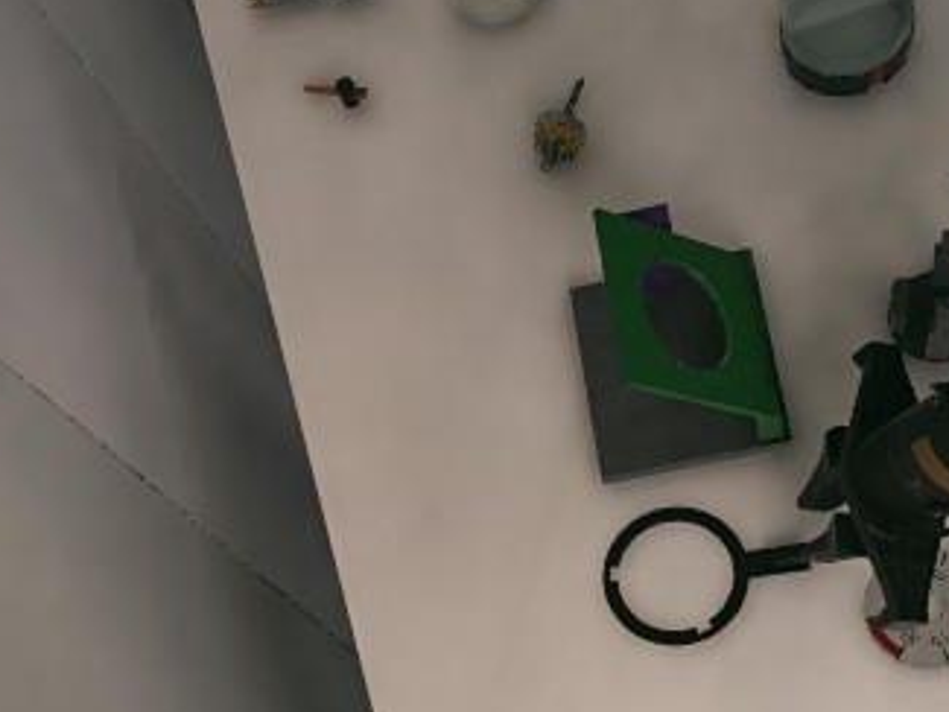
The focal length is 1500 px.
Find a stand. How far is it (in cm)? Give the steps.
Location: (670, 412)
Edges: (646, 207), (698, 466)
Size in the image = √((698 - 646)² + (466 - 207)²) = 264 px
Physical size ≈ 16.8 cm
Distance from the camera = focal length × physical size / size in the image = 1500 × 16.8 / 264 = 95.5 cm
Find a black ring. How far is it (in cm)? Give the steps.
Location: (743, 564)
Edges: (659, 507), (735, 616)
Size in the image = √((735 - 659)² + (616 - 507)²) = 133 px
Physical size ≈ 8.7 cm
Distance from the camera = focal length × physical size / size in the image = 1500 × 8.7 / 133 = 98.1 cm
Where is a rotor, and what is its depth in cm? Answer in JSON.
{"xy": [570, 138], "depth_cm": 104.9}
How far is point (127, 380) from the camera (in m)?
1.066
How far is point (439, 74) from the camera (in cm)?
112.0
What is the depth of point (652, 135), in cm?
106.1
